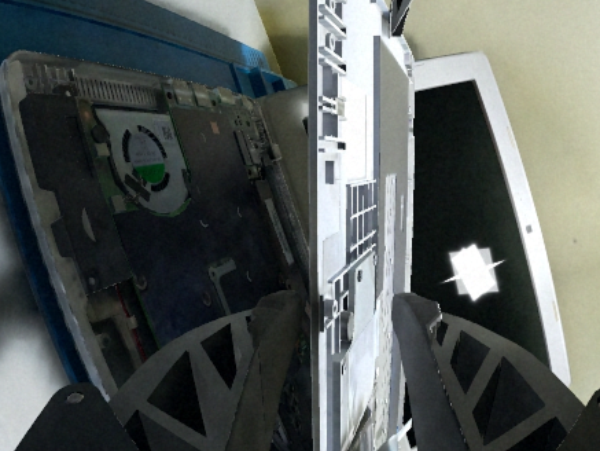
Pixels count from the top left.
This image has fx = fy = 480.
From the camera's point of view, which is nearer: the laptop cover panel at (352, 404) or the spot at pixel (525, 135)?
laptop cover panel at (352, 404)

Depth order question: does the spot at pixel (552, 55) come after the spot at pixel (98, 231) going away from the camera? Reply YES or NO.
YES.

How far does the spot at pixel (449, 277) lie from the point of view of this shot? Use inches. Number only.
13.5

